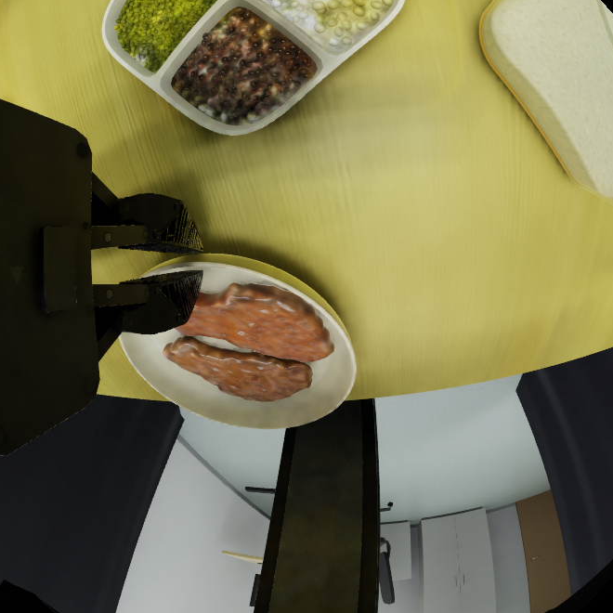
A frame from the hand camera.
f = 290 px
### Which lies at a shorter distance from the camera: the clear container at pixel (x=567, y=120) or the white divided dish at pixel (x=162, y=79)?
The clear container

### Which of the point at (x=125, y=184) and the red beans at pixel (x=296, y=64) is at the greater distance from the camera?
The point at (x=125, y=184)

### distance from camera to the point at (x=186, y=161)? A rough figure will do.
18 centimetres

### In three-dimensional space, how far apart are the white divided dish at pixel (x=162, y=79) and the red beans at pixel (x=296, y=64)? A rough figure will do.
8 centimetres

